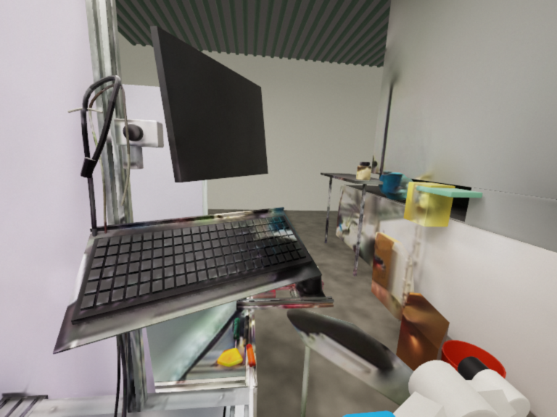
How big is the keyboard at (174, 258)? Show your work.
Real size: about 34.8 cm
Edge pixels: (82, 282), (292, 228)
Size in the image = sqrt((292 - 82)^2 + (282 - 228)^2) = 217 px
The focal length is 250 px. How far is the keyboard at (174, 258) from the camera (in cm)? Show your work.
Depth = focal length * real size / size in the image = 250 * 34.8 / 217 = 40.1 cm
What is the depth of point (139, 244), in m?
0.392
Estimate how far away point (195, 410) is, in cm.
52.6
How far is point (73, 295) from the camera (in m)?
0.318
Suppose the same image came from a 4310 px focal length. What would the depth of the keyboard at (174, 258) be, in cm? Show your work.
Depth = focal length * real size / size in the image = 4310 * 34.8 / 217 = 691.2 cm
